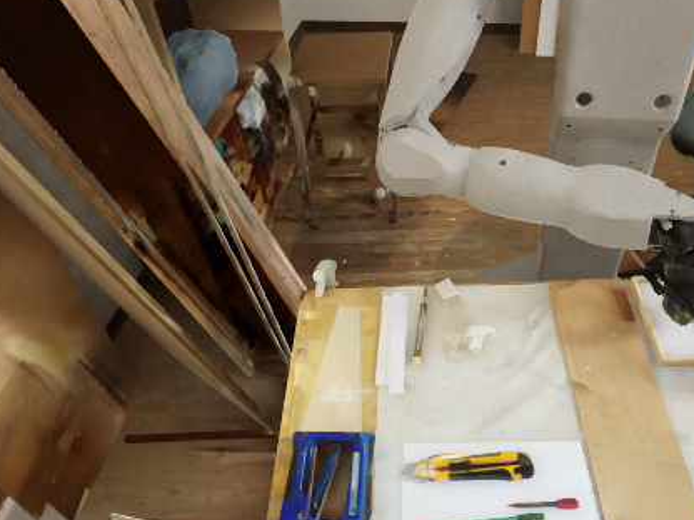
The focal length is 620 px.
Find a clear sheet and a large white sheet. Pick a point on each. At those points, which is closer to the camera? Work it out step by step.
Clear sheet: at (332, 340), depth ≈ 108.9 cm
Large white sheet: at (456, 500), depth ≈ 86.9 cm
Compare the depths: 86.9 < 108.9
Answer: large white sheet
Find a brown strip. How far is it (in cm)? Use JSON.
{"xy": [646, 494], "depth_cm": 85.9}
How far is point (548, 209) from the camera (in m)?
0.908
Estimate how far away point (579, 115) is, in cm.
101.4
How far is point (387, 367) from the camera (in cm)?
104.1
